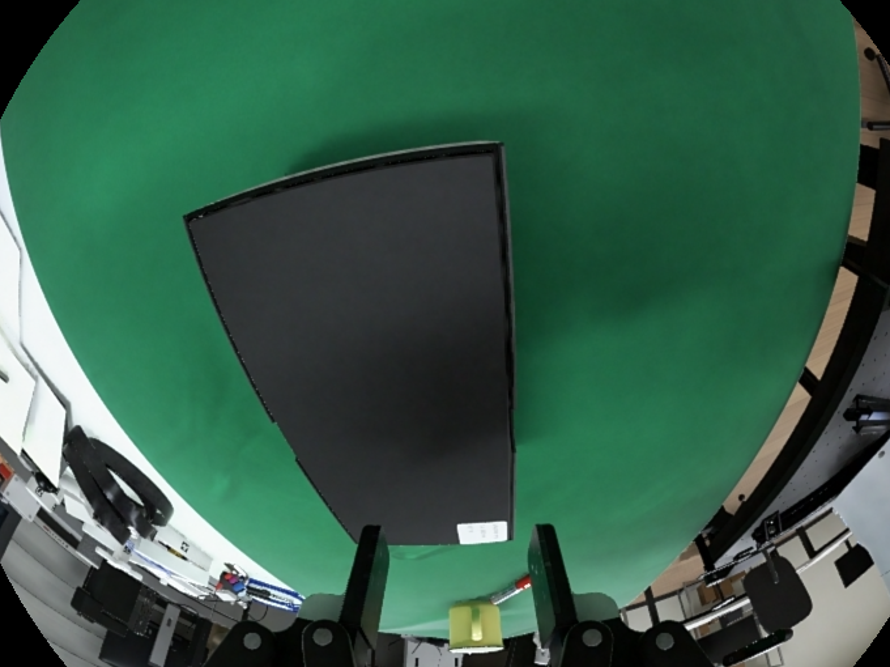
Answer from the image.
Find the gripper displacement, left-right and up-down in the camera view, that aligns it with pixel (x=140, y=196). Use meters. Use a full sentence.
The end effector points straight at pixel (x=140, y=196) after shifting 0.195m left and 0.134m up.
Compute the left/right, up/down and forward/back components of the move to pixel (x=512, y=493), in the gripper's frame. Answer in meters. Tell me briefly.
Move 0.026m right, 0.022m down and 0.043m forward.
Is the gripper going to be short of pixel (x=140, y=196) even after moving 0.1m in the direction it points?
No.
